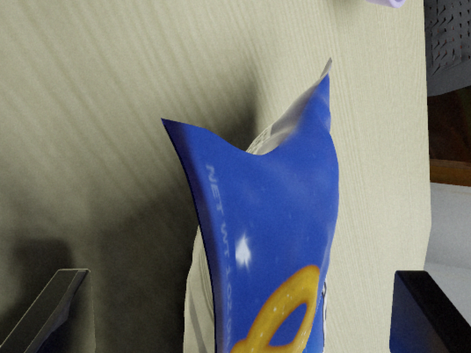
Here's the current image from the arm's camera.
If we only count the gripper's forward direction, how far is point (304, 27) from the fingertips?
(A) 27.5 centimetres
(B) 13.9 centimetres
B

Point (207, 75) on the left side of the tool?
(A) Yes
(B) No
A

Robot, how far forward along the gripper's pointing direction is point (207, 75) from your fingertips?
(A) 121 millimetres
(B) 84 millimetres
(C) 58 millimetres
C

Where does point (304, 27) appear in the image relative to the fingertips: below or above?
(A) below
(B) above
B

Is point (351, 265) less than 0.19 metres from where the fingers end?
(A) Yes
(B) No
B

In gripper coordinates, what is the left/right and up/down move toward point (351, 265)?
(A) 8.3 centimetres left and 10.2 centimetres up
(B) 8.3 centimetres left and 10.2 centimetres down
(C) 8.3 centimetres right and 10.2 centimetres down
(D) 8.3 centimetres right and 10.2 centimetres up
C

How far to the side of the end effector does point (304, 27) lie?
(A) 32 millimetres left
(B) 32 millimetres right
B

